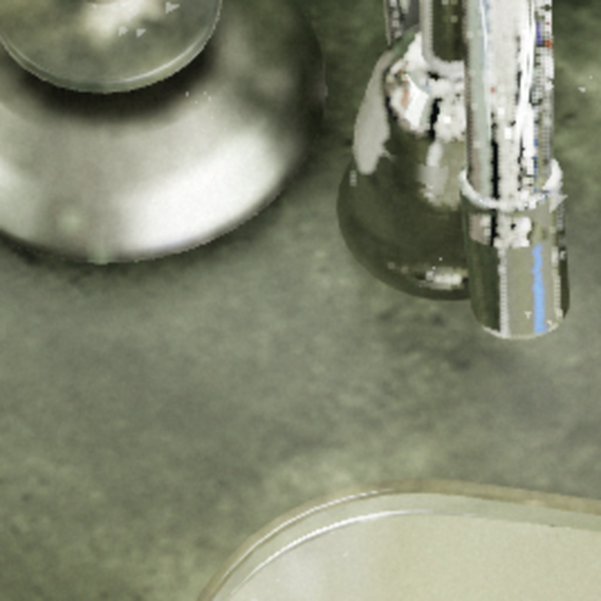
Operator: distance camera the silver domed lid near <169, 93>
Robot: 597 mm
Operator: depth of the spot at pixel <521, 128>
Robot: 444 mm
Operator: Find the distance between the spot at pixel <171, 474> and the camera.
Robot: 577 mm
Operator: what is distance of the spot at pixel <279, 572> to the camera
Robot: 589 mm
